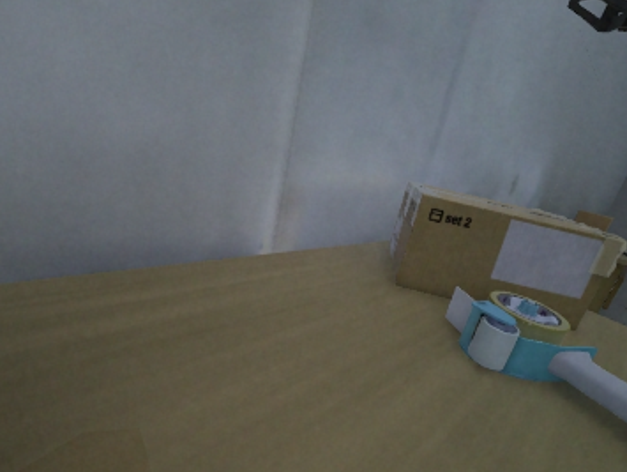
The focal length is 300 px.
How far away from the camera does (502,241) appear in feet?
1.527

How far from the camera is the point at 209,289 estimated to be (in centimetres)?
40.1

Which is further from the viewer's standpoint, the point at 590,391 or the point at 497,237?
the point at 497,237

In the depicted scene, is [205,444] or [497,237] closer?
[205,444]

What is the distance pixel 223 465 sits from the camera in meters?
0.198

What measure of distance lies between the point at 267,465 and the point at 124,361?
15.2cm

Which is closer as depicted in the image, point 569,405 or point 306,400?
point 306,400

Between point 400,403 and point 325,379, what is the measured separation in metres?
0.072

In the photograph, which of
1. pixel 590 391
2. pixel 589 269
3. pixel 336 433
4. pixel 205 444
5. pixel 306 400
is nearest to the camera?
pixel 205 444

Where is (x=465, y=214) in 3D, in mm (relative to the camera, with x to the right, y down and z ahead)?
(242, -30, 467)

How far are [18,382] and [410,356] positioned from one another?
0.347 m

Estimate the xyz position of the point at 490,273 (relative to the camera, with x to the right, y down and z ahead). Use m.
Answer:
(0.293, 0.064, 0.482)

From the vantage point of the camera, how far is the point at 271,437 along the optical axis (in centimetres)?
22.1

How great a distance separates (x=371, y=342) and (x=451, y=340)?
11.9 cm

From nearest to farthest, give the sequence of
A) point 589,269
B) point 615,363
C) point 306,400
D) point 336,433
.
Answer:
point 336,433 → point 306,400 → point 615,363 → point 589,269

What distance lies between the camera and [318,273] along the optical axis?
512 mm

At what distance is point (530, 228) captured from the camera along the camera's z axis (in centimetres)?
45.3

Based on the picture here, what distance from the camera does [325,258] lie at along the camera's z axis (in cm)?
58.0

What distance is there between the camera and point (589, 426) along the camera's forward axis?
282 mm

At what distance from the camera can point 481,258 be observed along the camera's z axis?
0.479 m

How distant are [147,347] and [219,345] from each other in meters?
0.063

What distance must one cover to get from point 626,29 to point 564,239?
36.6 cm

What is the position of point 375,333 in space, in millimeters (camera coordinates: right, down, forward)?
(79, 124, 372)
